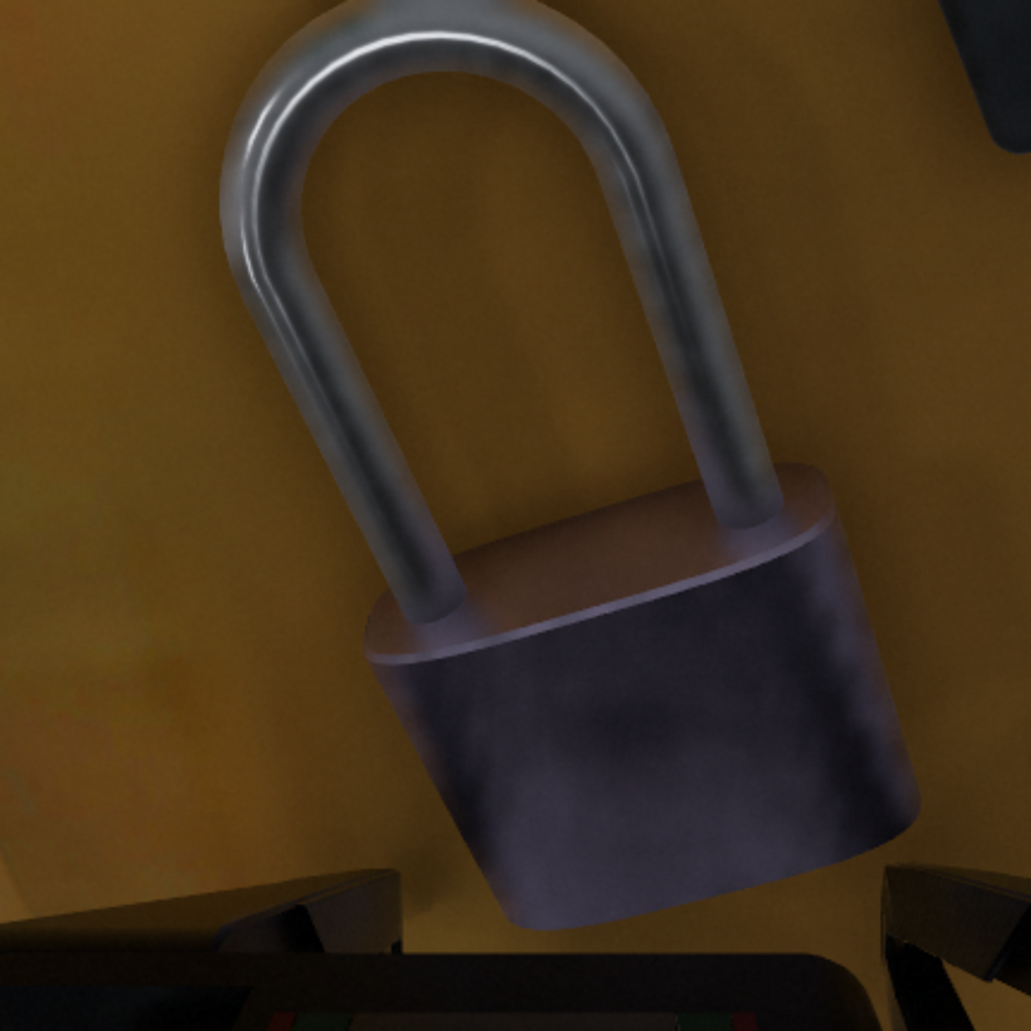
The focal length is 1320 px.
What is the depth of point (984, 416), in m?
0.148
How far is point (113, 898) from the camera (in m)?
0.185
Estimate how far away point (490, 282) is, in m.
0.139
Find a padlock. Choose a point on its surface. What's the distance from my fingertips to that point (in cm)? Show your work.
Where the fingertips would meet: at (644, 924), depth ≈ 17.9 cm
Padlock: at (662, 690), depth ≈ 14.0 cm
Forward = object depth - fingertip depth = 14.0 - 17.9 = -3.9 cm
Right of the fingertips ≈ 0.0 cm
Down from the fingertips ≈ -3.7 cm
Straight-line distance = √(forward² + right² + down²) = √((-3.9)² + 0.0² + (-3.7)²) = 5.4 cm
